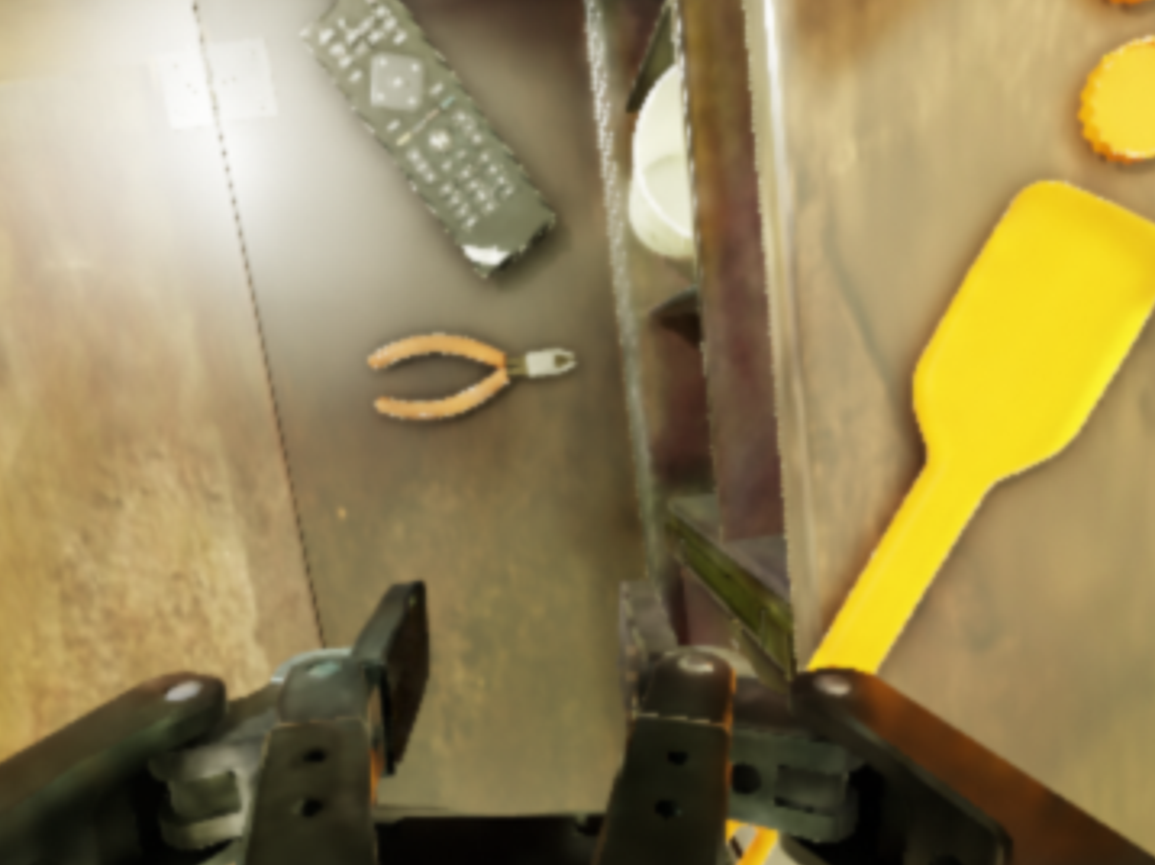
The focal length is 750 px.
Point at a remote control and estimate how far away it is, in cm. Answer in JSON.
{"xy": [411, 98], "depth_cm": 41.9}
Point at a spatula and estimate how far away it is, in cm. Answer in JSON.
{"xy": [1050, 340], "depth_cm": 22.1}
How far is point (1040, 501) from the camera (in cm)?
24.2
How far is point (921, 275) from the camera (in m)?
0.227
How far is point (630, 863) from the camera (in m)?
0.066
